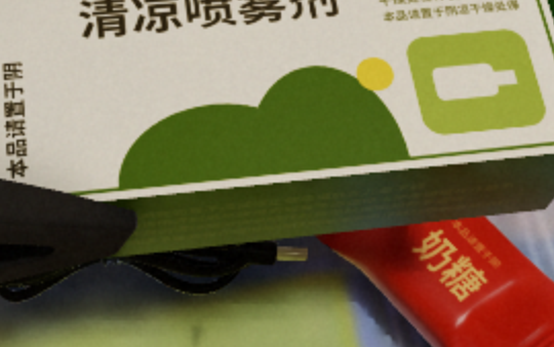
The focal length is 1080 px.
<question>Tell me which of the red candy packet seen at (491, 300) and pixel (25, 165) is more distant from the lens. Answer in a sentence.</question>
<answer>That's the red candy packet seen at (491, 300).</answer>
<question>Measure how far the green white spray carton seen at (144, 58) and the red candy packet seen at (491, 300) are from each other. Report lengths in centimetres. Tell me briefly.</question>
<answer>Just about 12.0 cm.</answer>
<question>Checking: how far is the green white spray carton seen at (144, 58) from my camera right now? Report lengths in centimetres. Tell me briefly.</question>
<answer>Approximately 20.6 cm.</answer>
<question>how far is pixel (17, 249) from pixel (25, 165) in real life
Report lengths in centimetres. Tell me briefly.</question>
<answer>Close to 1.6 cm.</answer>
